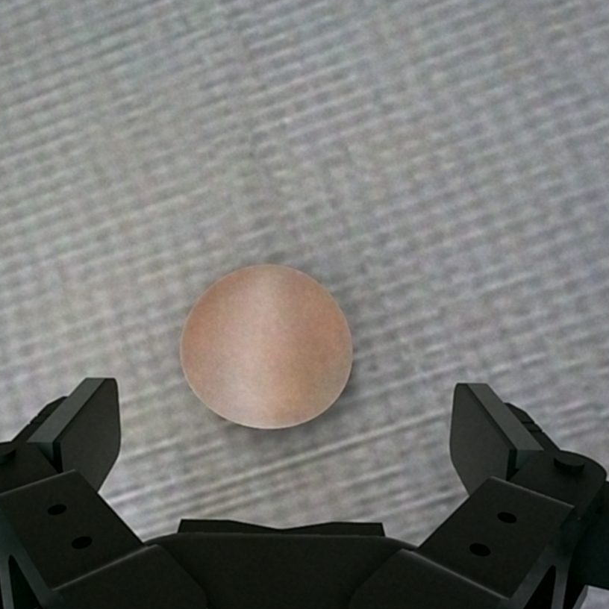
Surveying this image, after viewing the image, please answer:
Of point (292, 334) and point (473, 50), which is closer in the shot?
point (292, 334)

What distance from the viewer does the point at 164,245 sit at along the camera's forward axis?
263mm

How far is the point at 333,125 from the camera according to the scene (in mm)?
264

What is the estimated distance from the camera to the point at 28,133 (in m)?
0.276

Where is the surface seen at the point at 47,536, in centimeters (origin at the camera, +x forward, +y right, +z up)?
(7.3, -3.3, -3.0)

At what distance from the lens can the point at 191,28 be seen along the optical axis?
0.908 ft

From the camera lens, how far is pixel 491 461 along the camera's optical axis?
121 millimetres

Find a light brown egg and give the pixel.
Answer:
(233, 333)

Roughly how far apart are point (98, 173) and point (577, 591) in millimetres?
248

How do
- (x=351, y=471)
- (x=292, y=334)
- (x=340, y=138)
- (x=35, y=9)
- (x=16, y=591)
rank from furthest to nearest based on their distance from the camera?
(x=35, y=9) > (x=340, y=138) > (x=351, y=471) > (x=292, y=334) > (x=16, y=591)

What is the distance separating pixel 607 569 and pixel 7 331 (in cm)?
25.1

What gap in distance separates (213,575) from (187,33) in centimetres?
26.3

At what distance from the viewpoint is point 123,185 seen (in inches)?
10.57

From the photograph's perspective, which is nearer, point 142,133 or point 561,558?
point 561,558

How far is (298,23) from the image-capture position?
0.894 feet

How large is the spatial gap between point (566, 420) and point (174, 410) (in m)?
0.163

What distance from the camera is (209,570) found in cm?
7.7

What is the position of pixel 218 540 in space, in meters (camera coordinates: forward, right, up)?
(0.083, -0.012, -0.034)
